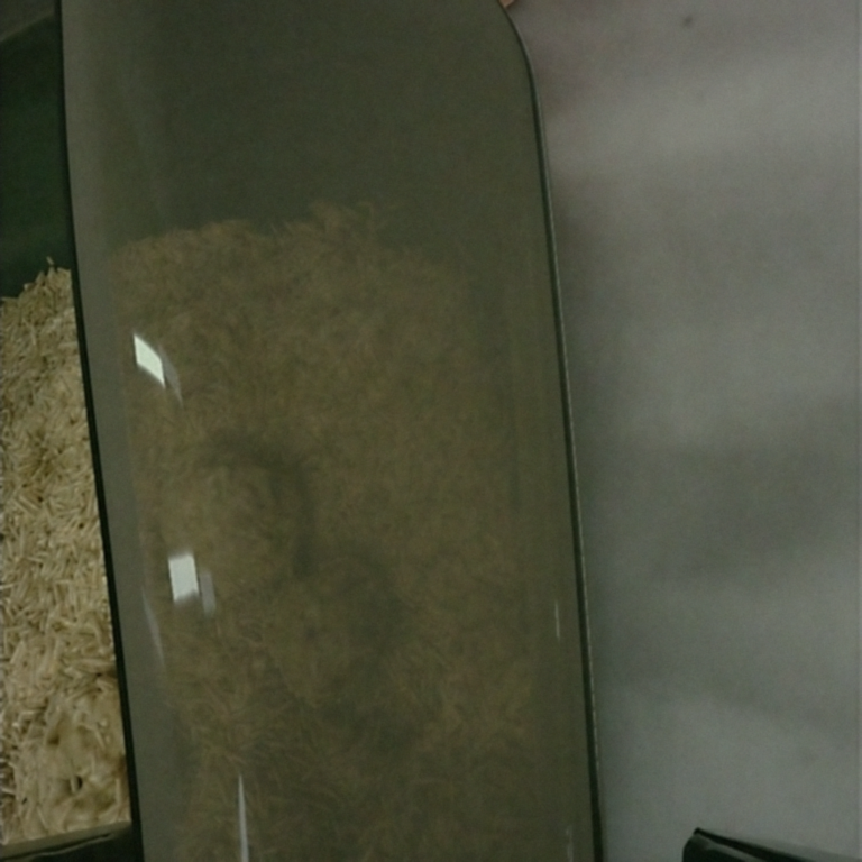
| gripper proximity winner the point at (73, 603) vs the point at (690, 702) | The point at (690, 702). |
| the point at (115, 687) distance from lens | 16 centimeters. |
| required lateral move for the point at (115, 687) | Left. |
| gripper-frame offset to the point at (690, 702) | Right 5 centimeters, down 2 centimeters, forward 4 centimeters. |
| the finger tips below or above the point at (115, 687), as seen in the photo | Below. |
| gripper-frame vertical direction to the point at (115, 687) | Down. |
